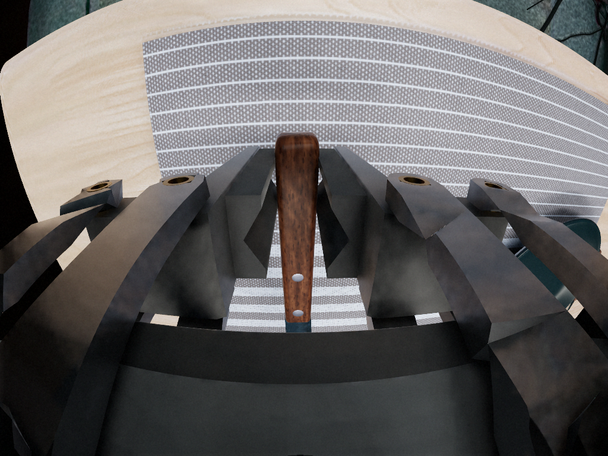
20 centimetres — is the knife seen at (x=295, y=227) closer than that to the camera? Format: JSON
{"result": true}

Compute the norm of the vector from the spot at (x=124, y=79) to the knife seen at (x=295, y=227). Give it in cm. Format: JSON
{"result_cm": 14.8}

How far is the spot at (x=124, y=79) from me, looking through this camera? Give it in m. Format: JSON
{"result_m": 0.130}

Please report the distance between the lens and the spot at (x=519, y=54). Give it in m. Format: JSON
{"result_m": 0.119}

